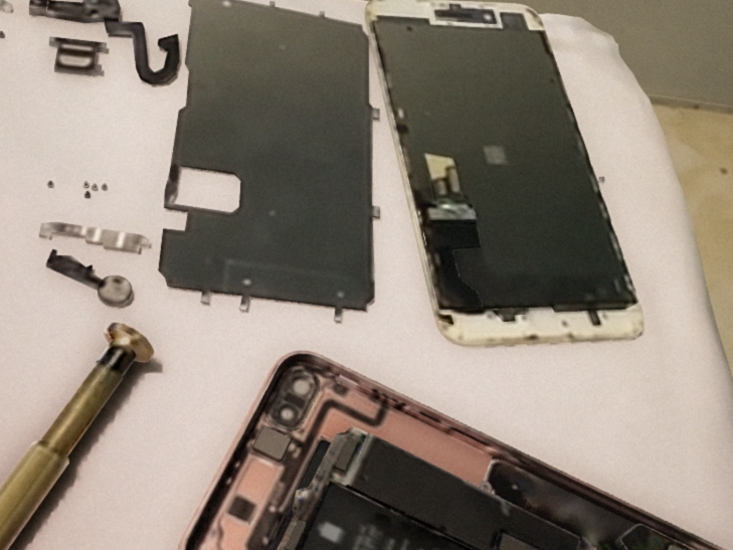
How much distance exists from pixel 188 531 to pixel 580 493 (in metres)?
0.119

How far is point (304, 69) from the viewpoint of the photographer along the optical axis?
370 millimetres

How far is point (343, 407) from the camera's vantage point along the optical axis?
0.302 metres

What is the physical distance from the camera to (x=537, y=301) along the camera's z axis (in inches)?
13.32

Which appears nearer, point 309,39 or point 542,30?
point 309,39

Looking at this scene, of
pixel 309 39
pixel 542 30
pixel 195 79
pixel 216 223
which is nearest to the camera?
pixel 216 223

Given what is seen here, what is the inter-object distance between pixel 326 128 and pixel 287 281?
67mm

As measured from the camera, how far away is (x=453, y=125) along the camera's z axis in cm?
37.1

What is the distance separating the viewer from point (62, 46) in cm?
34.7

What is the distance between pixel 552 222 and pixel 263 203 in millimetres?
104

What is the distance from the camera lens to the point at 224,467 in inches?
10.96

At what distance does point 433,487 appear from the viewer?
0.288 m

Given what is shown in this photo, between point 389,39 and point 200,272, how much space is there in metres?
0.131

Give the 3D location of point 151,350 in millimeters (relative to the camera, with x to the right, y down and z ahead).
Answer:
(-61, 22, 287)

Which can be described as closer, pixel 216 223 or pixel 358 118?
pixel 216 223

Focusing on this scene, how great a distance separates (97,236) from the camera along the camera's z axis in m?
0.312

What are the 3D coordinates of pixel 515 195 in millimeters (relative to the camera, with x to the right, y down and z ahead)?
(54, -29, 361)
